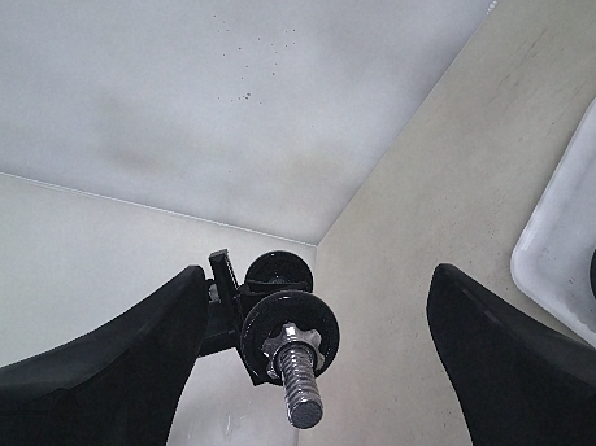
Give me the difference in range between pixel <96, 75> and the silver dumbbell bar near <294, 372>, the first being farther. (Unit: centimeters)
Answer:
Pixel <96, 75> is 43.7 centimeters farther back.
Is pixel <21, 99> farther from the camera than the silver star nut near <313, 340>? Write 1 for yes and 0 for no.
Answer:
1
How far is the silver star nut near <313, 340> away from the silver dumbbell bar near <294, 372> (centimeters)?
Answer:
Just about 4.4 centimeters.
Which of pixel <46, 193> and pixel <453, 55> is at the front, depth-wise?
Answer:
pixel <453, 55>
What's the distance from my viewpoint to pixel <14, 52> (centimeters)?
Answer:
Its depth is about 66.8 centimeters.
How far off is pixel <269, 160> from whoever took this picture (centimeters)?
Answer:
It's roughly 84.8 centimeters from the lens.
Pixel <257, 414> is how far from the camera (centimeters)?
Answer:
90.8 centimeters, roughly.
